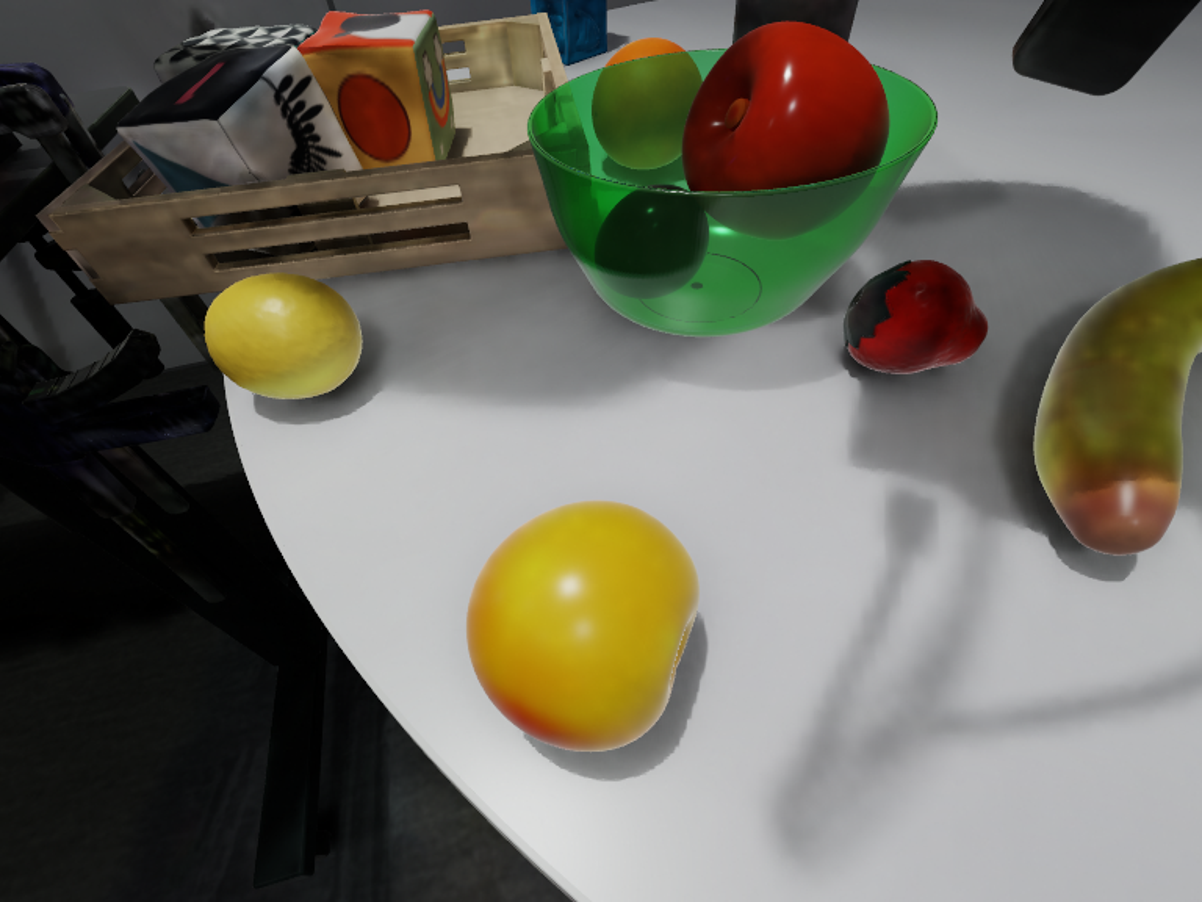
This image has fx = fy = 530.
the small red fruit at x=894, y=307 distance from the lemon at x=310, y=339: 22 cm.
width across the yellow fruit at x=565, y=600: 5 cm.
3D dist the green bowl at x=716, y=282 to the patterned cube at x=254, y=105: 25 cm.
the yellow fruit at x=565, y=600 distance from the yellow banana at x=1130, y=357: 20 cm.
